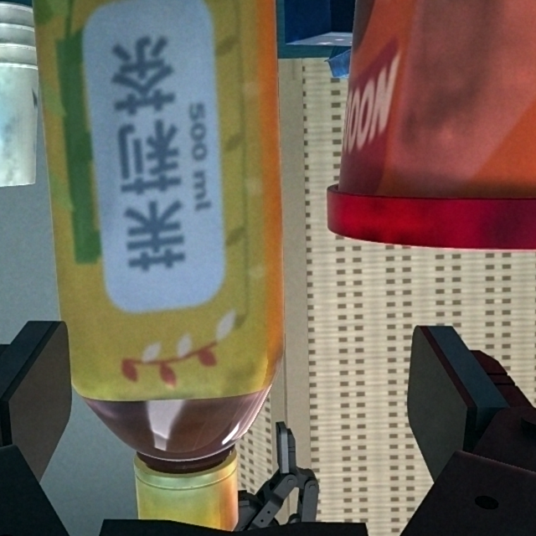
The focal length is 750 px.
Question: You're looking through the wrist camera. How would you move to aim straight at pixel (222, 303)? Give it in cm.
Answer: 0.5 cm to the left and 0.1 cm up should do it.

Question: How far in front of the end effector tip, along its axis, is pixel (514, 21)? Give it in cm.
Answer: Roughly 5.3 cm.

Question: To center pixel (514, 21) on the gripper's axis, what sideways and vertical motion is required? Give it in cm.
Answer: The sideways and vertical offset from the gripper's axis to pixel (514, 21) is 6.7 cm to the right and 6.8 cm up.

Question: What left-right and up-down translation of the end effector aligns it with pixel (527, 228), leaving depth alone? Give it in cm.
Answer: Shift it 7.0 cm to the right and 2.0 cm up.

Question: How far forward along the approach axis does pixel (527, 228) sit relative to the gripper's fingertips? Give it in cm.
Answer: I'd say 3.7 cm.

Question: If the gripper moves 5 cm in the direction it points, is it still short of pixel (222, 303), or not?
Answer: No.

